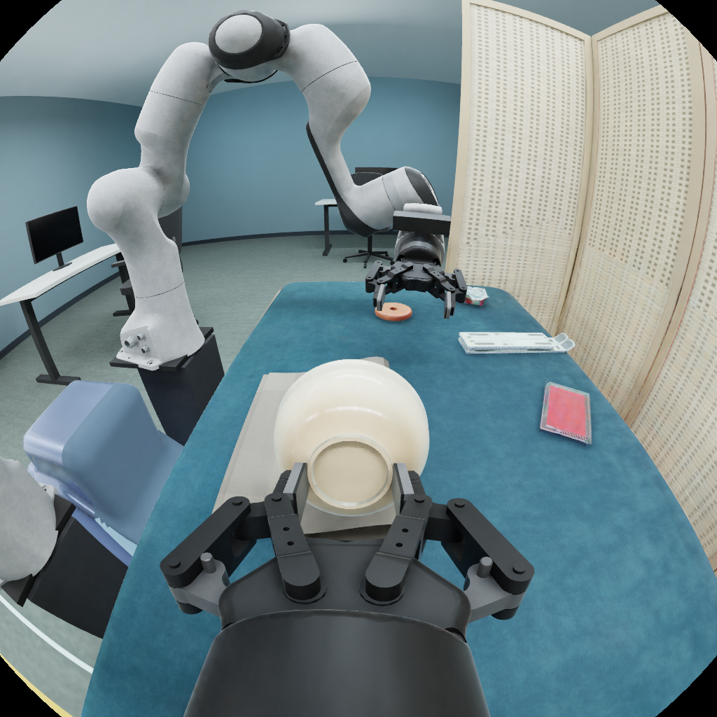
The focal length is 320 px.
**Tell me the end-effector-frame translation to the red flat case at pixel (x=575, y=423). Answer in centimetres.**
Right 34.1 centimetres, down 6.5 centimetres, forward 22.4 centimetres

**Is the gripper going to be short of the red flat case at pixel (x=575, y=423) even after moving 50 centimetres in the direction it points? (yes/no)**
No

